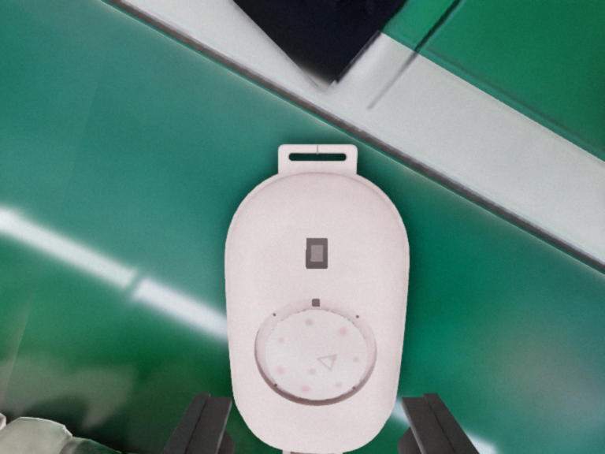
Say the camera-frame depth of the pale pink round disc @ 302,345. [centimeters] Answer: 12.9
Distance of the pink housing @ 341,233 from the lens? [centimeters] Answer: 12.3
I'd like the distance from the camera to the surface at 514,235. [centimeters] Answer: 14.7
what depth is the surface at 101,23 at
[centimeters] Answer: 13.1
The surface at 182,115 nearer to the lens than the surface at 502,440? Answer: Yes.
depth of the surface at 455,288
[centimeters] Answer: 15.6
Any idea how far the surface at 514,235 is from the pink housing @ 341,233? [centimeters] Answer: 10.0
